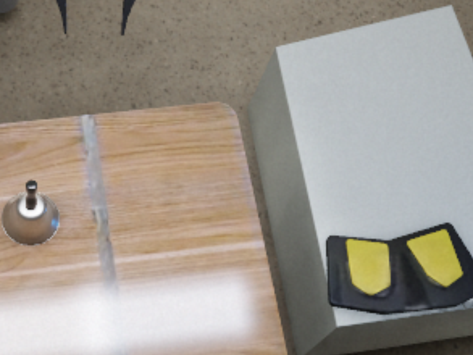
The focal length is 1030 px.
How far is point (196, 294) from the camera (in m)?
1.379
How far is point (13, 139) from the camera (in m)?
1.430
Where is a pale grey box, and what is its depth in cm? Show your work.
Pixel: (359, 128)
Endpoints: (359, 27), (434, 340)
Apparent size = sqrt((434 - 359)^2 + (340 - 27)^2) = 322 px
Physical size: about 68.8 cm
Depth = focal length * physical size / apparent size = 1030 * 68.8 / 322 = 220.1 cm
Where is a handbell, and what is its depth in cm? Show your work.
Pixel: (23, 217)
Endpoints: (11, 198), (51, 238)
Apparent size = sqrt((51 - 11)^2 + (238 - 198)^2) = 57 px
Physical size: about 7.7 cm
Depth = focal length * physical size / apparent size = 1030 * 7.7 / 57 = 139.1 cm
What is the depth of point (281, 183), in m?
2.252
